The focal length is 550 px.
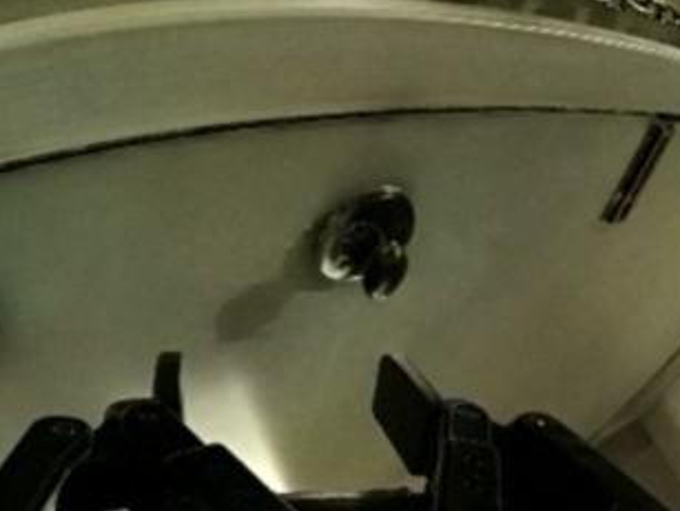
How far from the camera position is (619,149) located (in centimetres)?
33.0

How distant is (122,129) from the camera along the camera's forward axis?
0.158m

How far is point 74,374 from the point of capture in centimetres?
23.6

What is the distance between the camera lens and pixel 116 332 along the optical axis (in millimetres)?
231

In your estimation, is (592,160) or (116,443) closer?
(116,443)

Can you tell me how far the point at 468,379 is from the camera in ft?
1.575

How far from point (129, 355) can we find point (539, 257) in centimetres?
28.0

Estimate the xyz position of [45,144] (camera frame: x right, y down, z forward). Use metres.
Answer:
(-0.086, -0.036, 0.147)

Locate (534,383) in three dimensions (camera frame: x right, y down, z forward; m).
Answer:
(0.229, 0.138, 0.600)

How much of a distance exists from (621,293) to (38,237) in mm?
537

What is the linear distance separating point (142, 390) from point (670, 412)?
1618 millimetres

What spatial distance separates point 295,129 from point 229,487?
0.489 ft

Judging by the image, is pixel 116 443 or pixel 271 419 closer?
pixel 116 443

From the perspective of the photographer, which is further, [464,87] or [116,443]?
[464,87]

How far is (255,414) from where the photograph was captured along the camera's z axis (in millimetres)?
345

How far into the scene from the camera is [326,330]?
0.312 meters

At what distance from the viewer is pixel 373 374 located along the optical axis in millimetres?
381

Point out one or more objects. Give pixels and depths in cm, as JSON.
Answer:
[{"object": "chain link", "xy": [643, 7], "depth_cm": 21.9}]
